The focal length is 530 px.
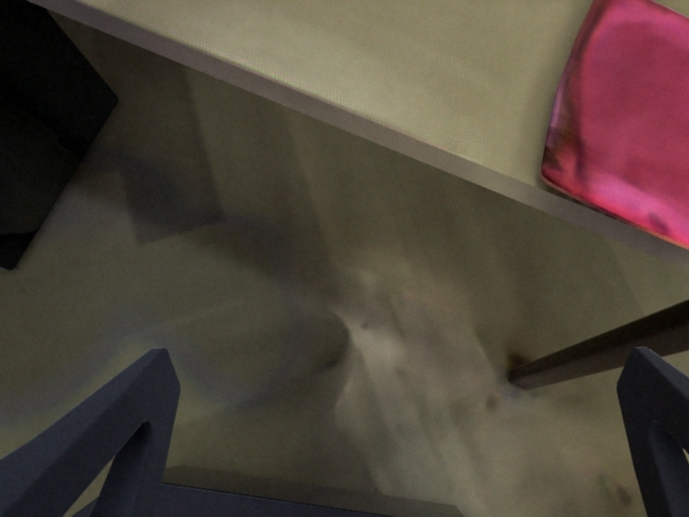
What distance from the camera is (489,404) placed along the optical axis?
98.3cm

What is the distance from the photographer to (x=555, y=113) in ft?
0.984

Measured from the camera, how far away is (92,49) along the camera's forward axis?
50.57 inches

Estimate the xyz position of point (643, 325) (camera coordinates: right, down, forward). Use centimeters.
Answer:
(32.4, 7.2, 55.0)

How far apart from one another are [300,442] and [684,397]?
0.965 m

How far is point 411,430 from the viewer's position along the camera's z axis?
3.217ft

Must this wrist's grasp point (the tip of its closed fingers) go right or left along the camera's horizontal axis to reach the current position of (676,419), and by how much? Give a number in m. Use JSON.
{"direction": "right", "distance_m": 0.048}

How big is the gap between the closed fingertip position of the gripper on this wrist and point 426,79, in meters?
0.257

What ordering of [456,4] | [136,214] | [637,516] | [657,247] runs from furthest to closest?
[136,214] > [637,516] > [456,4] > [657,247]

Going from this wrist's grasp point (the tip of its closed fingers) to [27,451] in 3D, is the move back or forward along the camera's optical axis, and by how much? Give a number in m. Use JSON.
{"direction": "back", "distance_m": 0.034}

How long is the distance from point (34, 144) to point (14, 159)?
4.8 centimetres

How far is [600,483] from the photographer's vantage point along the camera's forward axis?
3.041ft

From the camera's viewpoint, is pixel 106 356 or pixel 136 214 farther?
pixel 136 214

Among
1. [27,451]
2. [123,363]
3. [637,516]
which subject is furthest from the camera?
[123,363]

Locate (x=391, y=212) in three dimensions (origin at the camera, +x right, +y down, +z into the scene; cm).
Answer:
(10.1, -9.7, 111.1)

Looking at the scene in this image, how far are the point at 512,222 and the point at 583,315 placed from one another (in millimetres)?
235

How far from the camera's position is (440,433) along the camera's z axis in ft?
3.197

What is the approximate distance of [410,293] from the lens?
1057 millimetres

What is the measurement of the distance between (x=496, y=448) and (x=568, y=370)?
0.279 metres

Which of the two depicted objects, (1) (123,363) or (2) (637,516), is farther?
(1) (123,363)

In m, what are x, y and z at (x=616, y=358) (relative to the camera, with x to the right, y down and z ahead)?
(0.336, 0.123, 0.629)

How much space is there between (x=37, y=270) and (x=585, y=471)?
44.72 inches

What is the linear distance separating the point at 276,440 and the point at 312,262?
34.7cm

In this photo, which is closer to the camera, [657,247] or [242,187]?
[657,247]

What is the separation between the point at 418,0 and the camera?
13.73 inches

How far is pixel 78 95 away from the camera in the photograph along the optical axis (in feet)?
3.652

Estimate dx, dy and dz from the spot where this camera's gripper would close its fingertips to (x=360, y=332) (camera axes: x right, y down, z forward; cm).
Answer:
(2.0, 12.1, 92.5)
